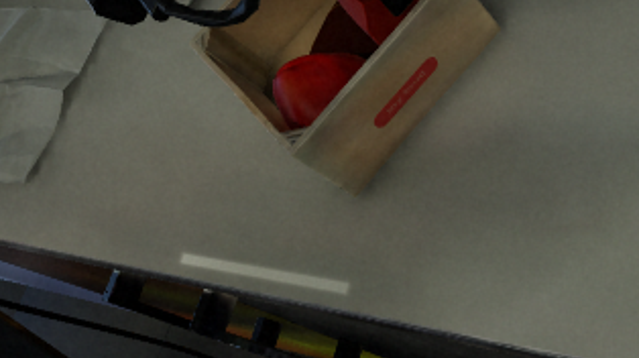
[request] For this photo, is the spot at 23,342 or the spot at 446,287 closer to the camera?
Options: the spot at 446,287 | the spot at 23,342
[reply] the spot at 446,287
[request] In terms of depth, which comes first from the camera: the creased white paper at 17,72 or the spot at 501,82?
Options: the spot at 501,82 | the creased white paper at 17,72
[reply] the spot at 501,82
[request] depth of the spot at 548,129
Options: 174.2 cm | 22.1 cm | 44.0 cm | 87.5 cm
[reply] 44.0 cm
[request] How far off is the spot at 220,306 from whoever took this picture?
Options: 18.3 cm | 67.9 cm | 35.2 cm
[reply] 67.9 cm
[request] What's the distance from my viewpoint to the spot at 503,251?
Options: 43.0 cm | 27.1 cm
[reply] 43.0 cm
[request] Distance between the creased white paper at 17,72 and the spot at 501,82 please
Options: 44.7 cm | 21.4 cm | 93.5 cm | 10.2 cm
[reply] 44.7 cm
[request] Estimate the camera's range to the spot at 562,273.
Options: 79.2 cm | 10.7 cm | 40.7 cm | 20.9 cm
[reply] 40.7 cm
